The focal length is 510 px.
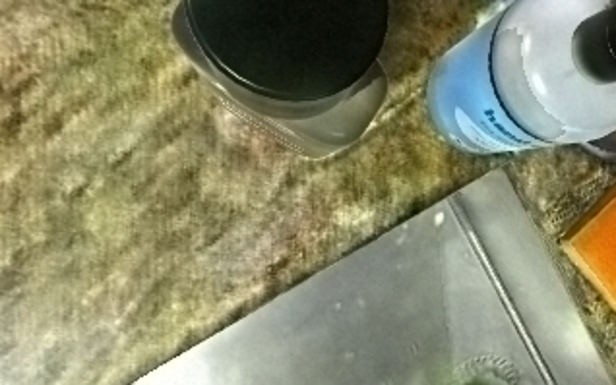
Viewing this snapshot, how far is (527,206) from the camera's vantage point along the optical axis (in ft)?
1.012

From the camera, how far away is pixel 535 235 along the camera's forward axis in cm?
32.2

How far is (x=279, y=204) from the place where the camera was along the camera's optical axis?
29.2cm

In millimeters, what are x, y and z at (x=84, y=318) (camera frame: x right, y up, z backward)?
(-101, -62, -289)

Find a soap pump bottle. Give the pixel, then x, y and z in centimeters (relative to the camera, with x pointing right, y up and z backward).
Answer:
[520, 70], at (8.1, 4.6, -17.6)

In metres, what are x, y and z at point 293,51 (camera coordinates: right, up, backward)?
(-0.001, 0.031, -0.117)

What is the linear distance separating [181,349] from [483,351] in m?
0.295

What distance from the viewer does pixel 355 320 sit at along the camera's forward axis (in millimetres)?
455

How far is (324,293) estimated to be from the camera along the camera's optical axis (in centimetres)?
45.2

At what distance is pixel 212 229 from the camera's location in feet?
0.954

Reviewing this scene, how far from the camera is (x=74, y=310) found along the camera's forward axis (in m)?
0.289

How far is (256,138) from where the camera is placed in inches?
11.43
